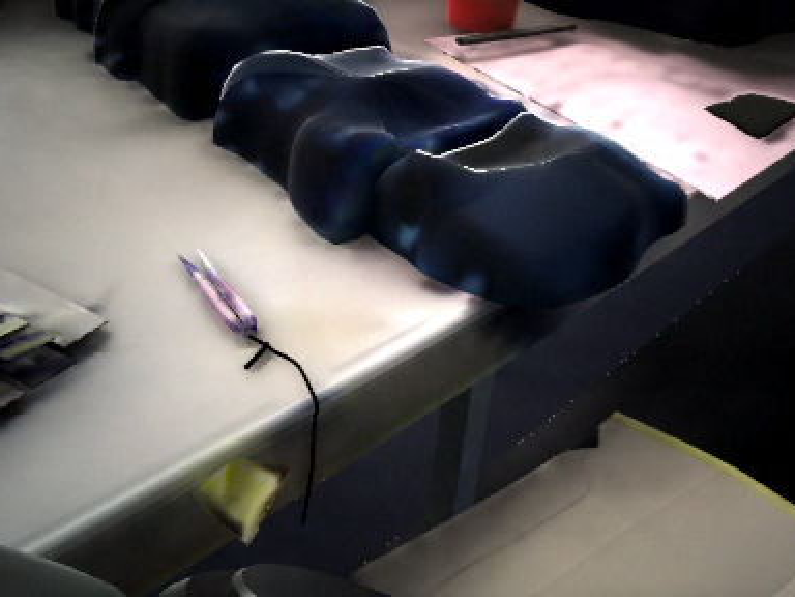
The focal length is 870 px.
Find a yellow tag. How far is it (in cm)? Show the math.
Location: (239, 486)
Opposite edges: (213, 475), (271, 506)
Size in pixels = √((271 - 213)² + (506 - 475)²) = 66 px
Physical size ≈ 3.4 cm
Distance = focal length · physical size / size in pixels = 870 · 3.4 / 66 = 44.8 cm
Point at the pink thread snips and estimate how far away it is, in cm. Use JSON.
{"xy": [210, 297], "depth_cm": 56.6}
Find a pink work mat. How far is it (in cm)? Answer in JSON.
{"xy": [609, 71], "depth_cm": 109.3}
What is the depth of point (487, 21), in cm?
113.8
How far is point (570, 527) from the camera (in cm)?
57.9
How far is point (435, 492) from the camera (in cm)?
107.6
